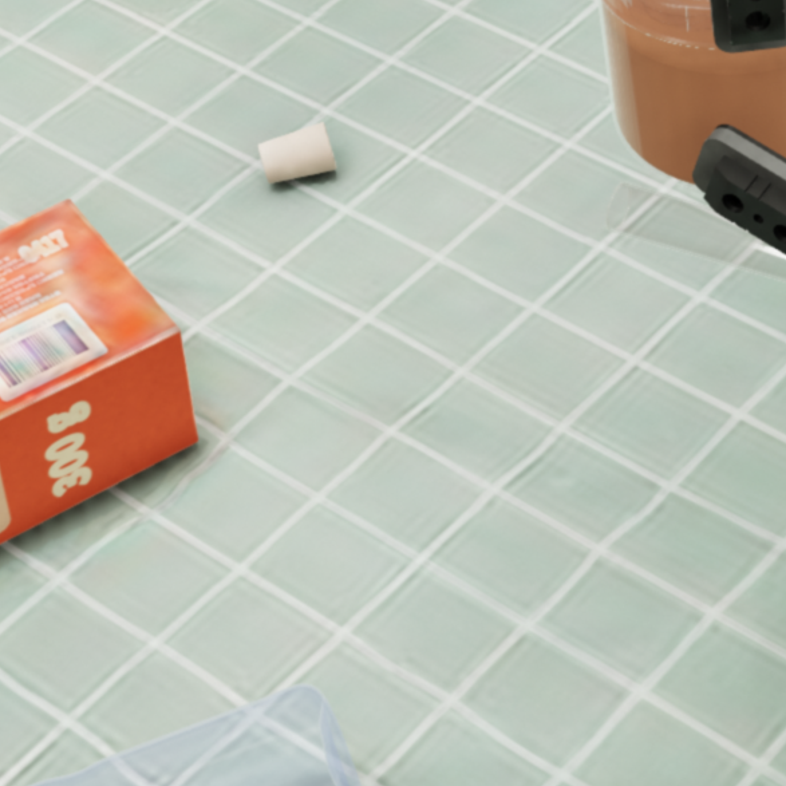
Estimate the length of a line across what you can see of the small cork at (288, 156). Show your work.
Real size: about 2.7 cm
Edge pixels: (262, 164), (330, 145)
Size in the image = sqrt((330 - 262)^2 + (164 - 145)^2) = 71 px
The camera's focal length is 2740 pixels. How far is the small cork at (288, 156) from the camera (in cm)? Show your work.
Distance from the camera = focal length * real size / size in the image = 2740 * 2.7 / 71 = 104.2 cm
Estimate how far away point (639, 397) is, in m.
0.965
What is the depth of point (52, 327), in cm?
93.0
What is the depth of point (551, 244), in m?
1.030
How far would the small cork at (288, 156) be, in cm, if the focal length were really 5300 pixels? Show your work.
Distance from the camera = focal length * real size / size in the image = 5300 * 2.7 / 71 = 201.5 cm
